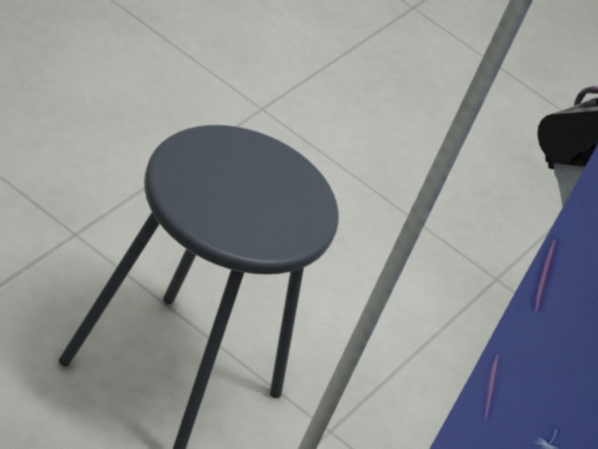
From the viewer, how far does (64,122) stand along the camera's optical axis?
150.76 inches

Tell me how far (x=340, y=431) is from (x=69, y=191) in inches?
27.48

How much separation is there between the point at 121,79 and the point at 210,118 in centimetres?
19.6

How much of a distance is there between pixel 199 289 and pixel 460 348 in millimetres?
509

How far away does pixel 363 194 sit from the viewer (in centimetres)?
394.9

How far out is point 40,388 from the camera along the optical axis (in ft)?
10.91

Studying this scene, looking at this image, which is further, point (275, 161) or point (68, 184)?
point (68, 184)

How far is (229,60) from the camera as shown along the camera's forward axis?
4128 millimetres

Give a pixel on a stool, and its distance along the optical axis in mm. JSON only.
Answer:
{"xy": [234, 171], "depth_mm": 3159}

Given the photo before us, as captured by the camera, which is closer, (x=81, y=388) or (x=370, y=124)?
(x=81, y=388)

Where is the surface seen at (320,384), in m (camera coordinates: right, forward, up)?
(0.039, 3.532, -0.287)

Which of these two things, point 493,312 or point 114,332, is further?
point 493,312

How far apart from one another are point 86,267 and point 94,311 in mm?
287

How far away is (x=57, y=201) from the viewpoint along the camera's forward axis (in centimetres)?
366.4

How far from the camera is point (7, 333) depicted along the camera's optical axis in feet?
11.13

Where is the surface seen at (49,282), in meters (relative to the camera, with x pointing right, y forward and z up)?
(-0.445, 3.508, -0.104)

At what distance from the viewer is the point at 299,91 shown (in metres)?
4.12

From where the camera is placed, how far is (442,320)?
12.309 ft
